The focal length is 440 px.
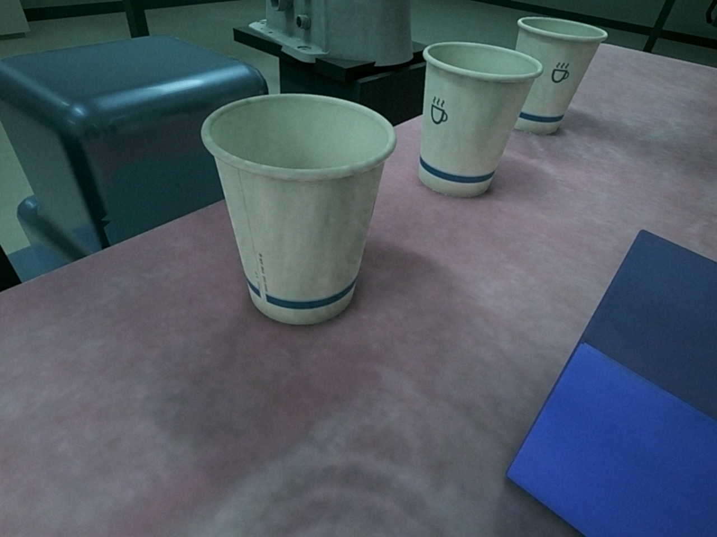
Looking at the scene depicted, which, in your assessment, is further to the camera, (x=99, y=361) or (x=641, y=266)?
(x=99, y=361)

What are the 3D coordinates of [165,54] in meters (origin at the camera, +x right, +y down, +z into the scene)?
(-0.192, -0.213, 0.434)

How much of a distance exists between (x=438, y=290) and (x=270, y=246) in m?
0.099

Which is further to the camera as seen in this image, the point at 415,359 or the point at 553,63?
the point at 553,63

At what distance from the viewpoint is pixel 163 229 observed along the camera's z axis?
0.815 ft

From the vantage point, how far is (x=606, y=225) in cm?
29.0

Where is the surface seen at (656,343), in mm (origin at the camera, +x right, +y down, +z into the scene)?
(75, 19, 110)

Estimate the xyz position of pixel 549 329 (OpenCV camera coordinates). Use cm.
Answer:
(9.3, 3.0, 21.2)

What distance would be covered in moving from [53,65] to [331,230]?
1.237ft

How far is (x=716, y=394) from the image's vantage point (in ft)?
0.330

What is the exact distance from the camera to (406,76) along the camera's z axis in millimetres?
540

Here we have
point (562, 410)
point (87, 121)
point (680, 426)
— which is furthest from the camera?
point (87, 121)

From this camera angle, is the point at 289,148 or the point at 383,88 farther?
the point at 383,88

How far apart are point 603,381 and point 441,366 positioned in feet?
0.281

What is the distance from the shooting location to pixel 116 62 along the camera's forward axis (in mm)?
404

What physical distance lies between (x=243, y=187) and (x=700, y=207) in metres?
0.336

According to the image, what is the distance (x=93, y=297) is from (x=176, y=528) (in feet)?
0.389

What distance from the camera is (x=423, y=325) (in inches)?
8.16

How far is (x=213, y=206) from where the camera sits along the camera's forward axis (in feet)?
0.889

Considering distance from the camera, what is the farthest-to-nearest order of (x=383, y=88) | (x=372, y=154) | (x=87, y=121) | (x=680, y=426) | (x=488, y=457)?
(x=383, y=88), (x=87, y=121), (x=372, y=154), (x=488, y=457), (x=680, y=426)

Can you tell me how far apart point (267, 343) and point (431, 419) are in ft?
0.251

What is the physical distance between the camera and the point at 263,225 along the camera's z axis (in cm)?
16.1

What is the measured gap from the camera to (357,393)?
176mm
